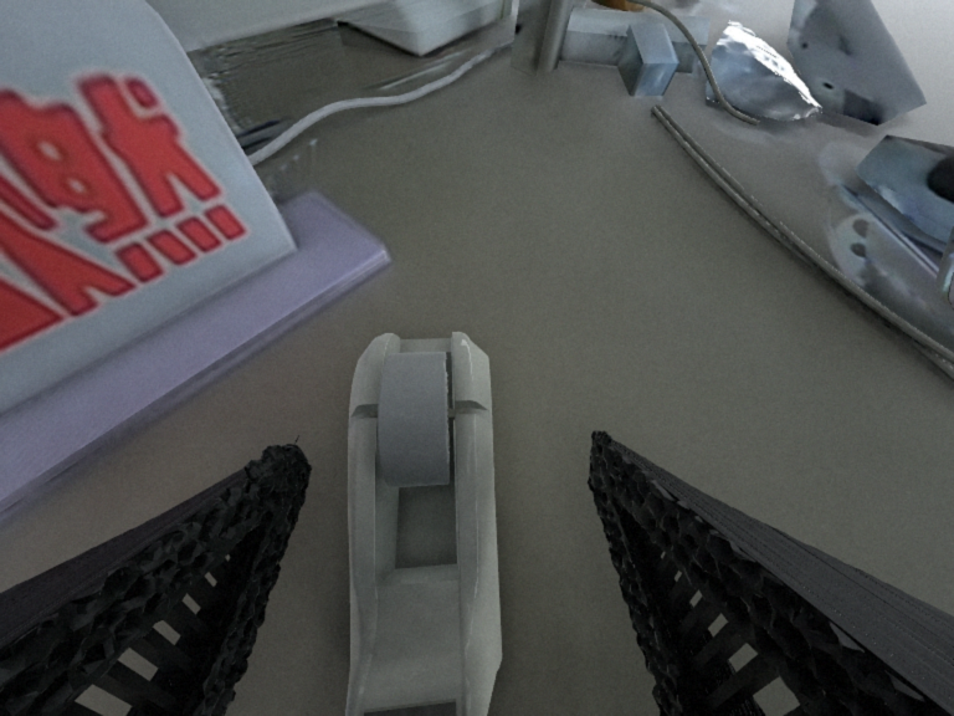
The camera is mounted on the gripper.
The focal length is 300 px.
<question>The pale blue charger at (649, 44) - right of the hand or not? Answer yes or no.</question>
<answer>yes</answer>
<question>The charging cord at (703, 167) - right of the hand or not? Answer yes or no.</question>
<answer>yes</answer>
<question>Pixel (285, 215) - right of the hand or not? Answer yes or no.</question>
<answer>no</answer>
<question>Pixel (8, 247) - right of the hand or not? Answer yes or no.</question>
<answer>no</answer>
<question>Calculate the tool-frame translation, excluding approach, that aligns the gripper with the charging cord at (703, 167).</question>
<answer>21.2 cm to the right, then 9.1 cm up</answer>
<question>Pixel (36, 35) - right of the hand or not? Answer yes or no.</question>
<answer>no</answer>
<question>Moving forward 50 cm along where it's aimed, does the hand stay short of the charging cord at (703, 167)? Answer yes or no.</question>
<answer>no</answer>
